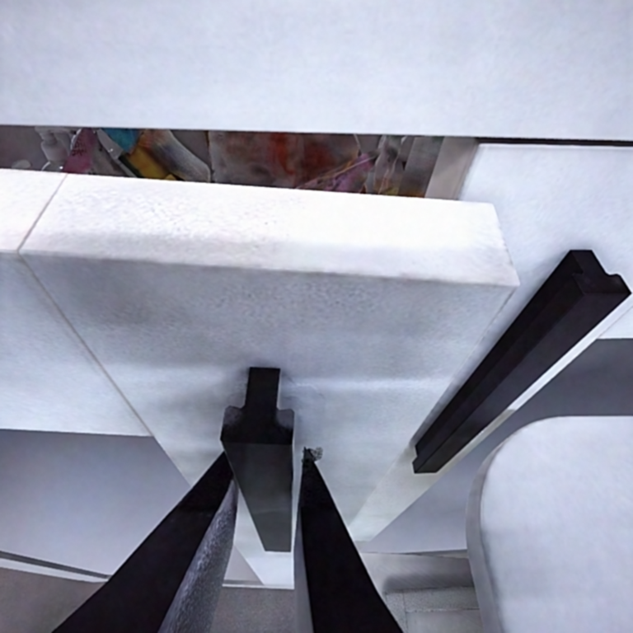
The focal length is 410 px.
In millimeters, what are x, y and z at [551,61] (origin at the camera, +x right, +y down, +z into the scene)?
(37, -41, 65)

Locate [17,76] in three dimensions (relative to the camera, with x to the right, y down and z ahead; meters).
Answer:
(-0.046, -0.037, 0.063)

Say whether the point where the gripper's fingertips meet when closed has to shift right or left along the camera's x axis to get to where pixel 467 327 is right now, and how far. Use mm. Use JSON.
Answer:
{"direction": "right", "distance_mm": 36}

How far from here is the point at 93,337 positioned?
71 mm

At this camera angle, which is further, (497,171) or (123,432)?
(123,432)

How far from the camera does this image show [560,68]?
0.066 m

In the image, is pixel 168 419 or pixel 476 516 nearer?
pixel 168 419

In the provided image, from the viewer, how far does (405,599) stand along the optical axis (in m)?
0.438

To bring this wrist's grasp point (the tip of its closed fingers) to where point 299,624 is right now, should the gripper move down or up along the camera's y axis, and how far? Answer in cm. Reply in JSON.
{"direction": "down", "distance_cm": 2.1}

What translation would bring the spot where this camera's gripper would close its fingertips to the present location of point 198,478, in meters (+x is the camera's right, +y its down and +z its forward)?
(-0.029, 0.020, 0.039)

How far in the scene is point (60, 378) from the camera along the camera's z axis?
8.4 centimetres

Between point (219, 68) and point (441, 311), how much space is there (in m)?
0.050

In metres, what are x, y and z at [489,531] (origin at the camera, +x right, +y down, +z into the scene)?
(0.060, 0.074, 0.142)

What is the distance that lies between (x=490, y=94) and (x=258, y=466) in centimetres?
7.9

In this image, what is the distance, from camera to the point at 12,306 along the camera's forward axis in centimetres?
6.4

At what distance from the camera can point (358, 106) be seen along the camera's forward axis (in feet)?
0.228

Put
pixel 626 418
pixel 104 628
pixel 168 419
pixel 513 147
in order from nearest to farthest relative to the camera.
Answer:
pixel 104 628 < pixel 513 147 < pixel 168 419 < pixel 626 418

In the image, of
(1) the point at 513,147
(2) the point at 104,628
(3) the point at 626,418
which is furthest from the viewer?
(3) the point at 626,418

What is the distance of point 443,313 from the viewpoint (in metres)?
0.062

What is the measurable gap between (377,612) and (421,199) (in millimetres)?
65

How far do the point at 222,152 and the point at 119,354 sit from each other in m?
0.612

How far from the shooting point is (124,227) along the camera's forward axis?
0.191ft

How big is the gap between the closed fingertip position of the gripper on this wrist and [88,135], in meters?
0.576

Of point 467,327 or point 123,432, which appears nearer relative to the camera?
point 467,327

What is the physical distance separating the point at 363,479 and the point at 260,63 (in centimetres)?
12.3

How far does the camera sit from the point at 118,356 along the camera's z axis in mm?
76
